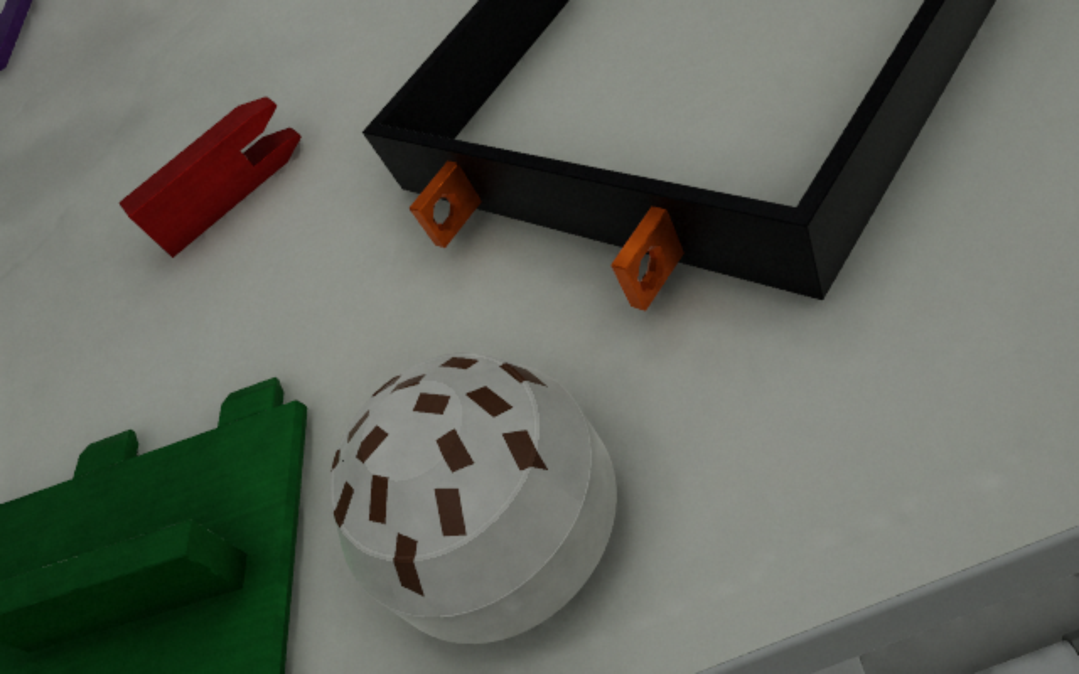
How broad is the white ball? About 4.7 cm, judging by the image.
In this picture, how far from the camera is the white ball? It's roughly 12.9 cm from the lens.
